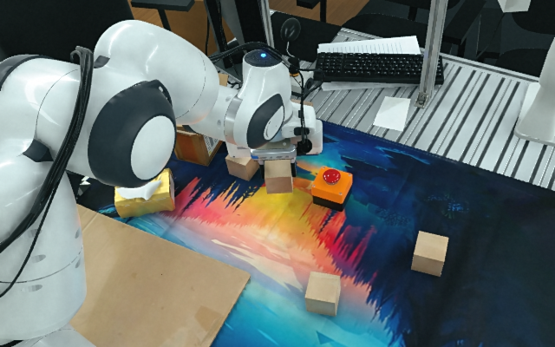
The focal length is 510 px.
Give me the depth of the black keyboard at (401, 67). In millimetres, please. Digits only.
1419

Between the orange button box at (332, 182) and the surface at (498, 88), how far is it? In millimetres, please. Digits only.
607

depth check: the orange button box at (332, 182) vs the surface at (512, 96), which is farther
surface at (512, 96)

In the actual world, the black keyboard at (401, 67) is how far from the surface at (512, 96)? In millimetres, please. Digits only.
305

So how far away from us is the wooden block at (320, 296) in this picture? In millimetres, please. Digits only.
961

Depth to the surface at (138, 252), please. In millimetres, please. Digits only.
1135

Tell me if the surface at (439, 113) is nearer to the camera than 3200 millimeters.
Yes

